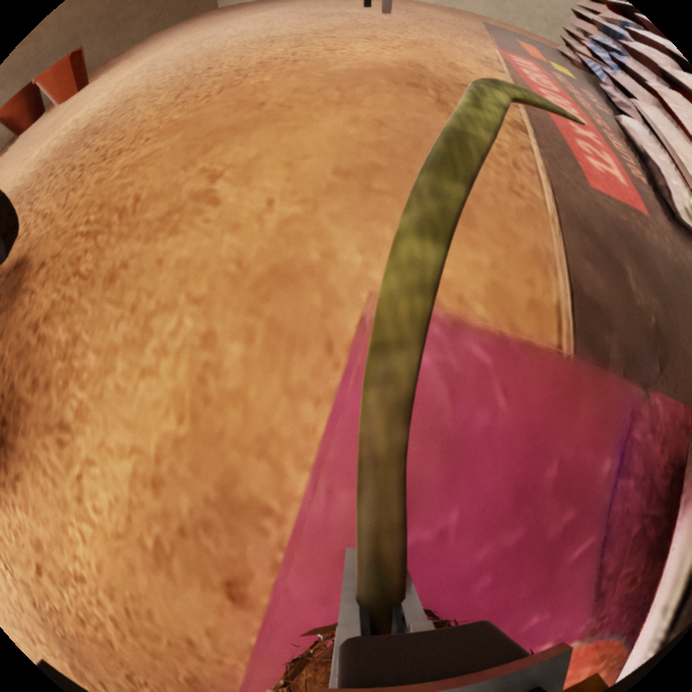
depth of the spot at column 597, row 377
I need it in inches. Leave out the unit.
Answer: 7.4
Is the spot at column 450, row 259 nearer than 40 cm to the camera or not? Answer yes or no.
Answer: Yes.
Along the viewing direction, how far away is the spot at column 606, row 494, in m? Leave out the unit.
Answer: 0.154
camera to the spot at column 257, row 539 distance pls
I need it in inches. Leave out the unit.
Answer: 6.0
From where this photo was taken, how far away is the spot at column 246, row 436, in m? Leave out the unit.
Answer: 0.176
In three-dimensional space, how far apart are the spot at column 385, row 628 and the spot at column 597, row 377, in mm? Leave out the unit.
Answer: 233
